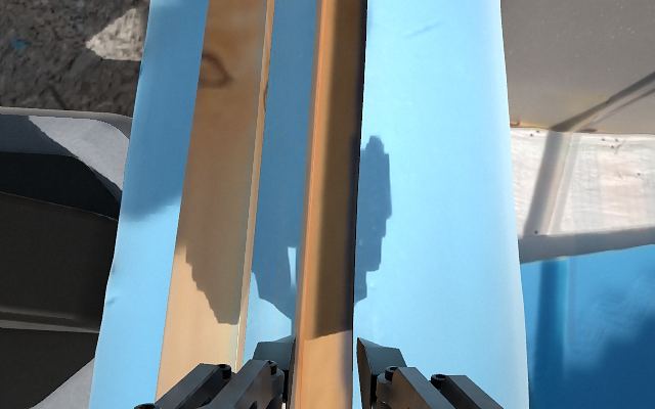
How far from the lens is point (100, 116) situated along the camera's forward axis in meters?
0.772

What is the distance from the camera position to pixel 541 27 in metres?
0.679

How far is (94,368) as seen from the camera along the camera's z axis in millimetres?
292

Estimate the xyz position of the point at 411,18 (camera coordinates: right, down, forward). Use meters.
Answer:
(0.047, -0.103, 0.310)

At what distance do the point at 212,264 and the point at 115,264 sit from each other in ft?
0.332

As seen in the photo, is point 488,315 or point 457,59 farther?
point 457,59

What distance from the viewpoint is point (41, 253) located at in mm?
585

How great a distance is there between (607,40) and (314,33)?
54.6 centimetres

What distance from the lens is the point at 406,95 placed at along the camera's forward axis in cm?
29.5

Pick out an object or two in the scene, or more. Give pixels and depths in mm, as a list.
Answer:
- long wooden plank (205, 296): 223 mm

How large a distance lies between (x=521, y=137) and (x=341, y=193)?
0.742 metres

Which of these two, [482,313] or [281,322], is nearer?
[281,322]

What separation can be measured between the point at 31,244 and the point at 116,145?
198 millimetres

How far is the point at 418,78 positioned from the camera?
30.1cm

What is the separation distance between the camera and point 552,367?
714 mm

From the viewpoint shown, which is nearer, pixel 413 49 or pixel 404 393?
pixel 404 393

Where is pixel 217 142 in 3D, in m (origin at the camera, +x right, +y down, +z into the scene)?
(-0.048, -0.027, 0.244)

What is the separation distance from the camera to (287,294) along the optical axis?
0.821ft
